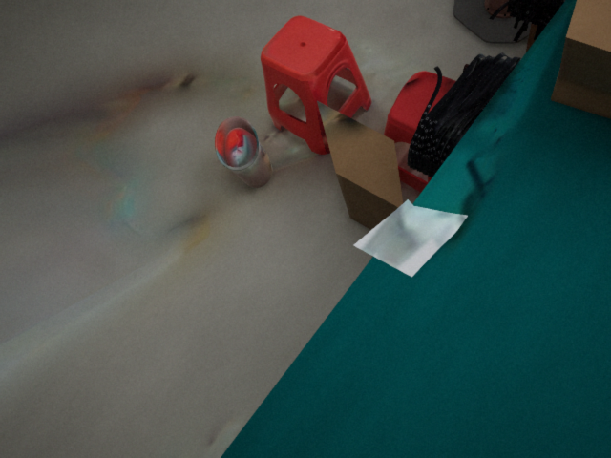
Of the cardboard box located at column 371, row 194 and the waste basket located at column 241, row 135, the shallower in depth is the cardboard box.
In this image, the depth of the white sheet located at column 412, row 236 is roughly 1.75 metres.
The camera sees the empty red plastic stool located at column 291, row 57 at a depth of 2.46 metres.
The image puts the spot at pixel column 394, row 140 at a depth of 2.36 metres.
